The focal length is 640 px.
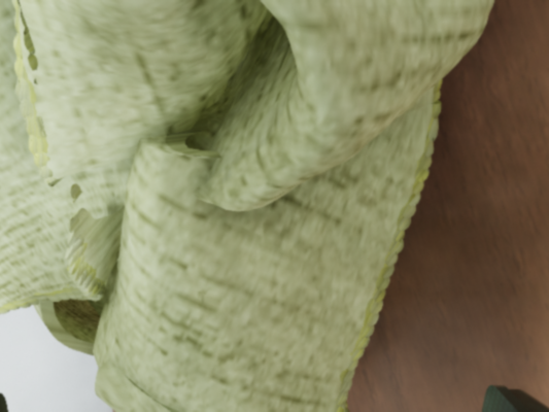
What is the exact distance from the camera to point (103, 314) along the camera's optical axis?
0.464 feet

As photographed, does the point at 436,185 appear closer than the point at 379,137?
No

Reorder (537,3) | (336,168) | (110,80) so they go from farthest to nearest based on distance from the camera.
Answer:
(537,3), (336,168), (110,80)

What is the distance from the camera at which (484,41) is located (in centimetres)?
14.8

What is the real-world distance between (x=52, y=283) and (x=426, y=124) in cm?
8.9

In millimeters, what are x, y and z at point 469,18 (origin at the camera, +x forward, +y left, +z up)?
(83, -25, 25)

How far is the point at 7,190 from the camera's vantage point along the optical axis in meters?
0.12

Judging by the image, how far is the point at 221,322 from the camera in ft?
0.38

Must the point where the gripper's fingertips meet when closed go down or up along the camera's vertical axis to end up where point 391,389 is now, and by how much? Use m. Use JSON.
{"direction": "down", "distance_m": 0.020}

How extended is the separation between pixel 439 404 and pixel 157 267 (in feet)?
0.32

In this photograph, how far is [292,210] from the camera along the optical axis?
0.379 ft

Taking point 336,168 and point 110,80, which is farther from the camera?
point 336,168

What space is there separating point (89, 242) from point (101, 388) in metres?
0.04

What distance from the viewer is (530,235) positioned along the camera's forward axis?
0.15 m

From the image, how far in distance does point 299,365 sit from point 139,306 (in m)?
0.03

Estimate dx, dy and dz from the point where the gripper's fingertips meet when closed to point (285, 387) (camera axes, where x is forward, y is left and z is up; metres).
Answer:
(0.034, -0.007, -0.004)

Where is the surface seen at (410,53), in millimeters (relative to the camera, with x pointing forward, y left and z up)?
(79, -17, 19)

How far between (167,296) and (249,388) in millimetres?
25

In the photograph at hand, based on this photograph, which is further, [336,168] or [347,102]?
[336,168]

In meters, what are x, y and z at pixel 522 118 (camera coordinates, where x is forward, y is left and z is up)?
(0.145, -0.057, 0.020)

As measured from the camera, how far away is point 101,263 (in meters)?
0.12

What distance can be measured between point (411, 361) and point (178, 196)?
0.322ft

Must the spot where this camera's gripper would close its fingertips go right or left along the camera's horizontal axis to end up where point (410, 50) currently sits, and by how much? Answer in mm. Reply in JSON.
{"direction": "right", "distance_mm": 21}

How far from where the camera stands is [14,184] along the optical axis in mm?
122

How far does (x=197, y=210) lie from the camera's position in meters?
0.11

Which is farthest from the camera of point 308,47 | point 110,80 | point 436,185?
point 436,185

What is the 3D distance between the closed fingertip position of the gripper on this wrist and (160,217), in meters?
0.04
